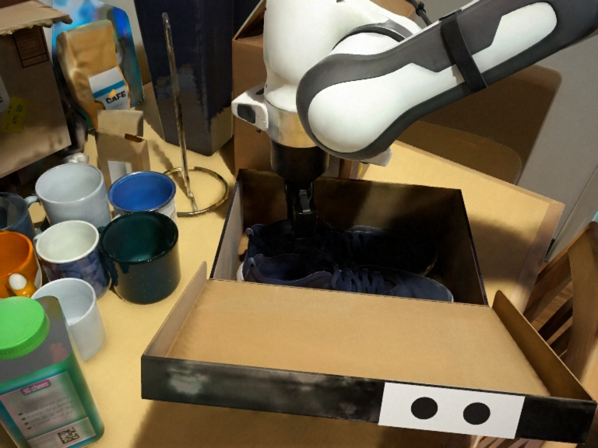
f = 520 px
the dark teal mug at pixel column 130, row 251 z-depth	76.3 centimeters
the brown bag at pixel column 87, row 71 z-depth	90.1 centimeters
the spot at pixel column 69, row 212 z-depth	70.5 centimeters
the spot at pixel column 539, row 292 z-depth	86.0 centimeters
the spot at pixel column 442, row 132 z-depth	165.8 centimeters
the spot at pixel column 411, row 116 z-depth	43.5 centimeters
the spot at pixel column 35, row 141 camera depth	77.2 centimeters
